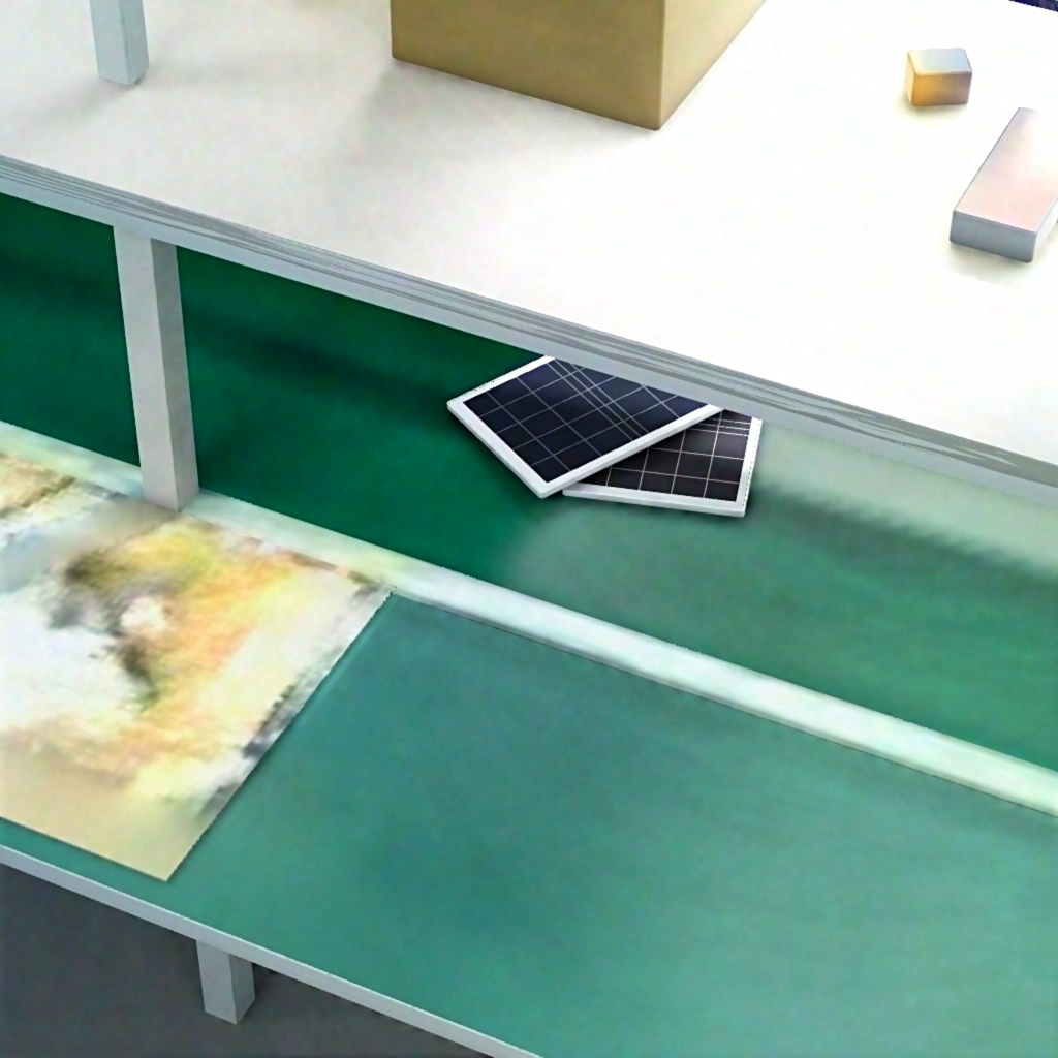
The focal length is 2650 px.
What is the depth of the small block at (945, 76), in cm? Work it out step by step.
Physical size ≈ 5.4 cm
Edge pixels: (904, 76), (972, 76)
Size in the image = 972 − 904 = 68 px
Distance = focal length × physical size ÷ size in the image = 2650 × 5.4 ÷ 68 = 210.4 cm
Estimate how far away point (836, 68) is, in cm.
204.6
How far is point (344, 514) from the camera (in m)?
2.308
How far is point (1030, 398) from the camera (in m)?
1.752
